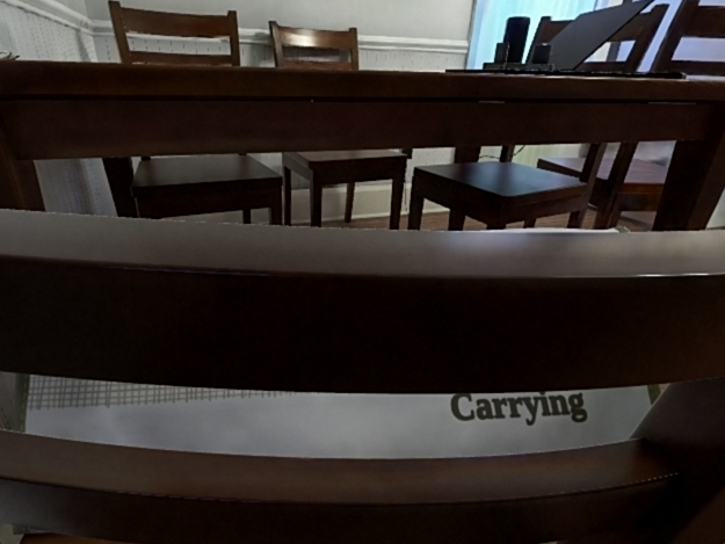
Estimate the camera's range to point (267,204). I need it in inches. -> 52.7 inches
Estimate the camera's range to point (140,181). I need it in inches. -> 47.2 inches
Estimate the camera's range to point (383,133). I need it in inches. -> 26.0 inches
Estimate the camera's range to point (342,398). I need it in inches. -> 13.3 inches
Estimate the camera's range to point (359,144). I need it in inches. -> 25.7 inches
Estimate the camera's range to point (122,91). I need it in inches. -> 18.4 inches
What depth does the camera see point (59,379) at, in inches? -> 11.5 inches
